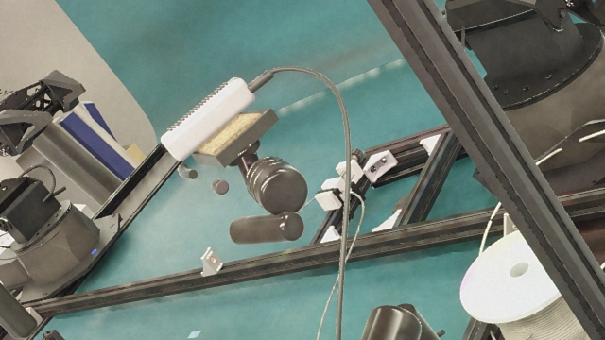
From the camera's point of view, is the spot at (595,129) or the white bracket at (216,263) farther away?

the white bracket at (216,263)

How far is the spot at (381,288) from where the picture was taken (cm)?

approx. 88.2 centimetres

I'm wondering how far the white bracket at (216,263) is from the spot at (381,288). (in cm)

approx. 25.5 centimetres

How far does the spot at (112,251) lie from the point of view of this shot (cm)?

approx. 146.1 centimetres

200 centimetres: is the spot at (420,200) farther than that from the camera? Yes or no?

no

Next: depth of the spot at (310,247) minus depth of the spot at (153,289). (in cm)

approx. -19.5 centimetres

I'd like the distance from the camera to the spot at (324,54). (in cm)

approx. 148.7 centimetres

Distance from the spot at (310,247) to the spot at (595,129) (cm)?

approx. 33.7 centimetres

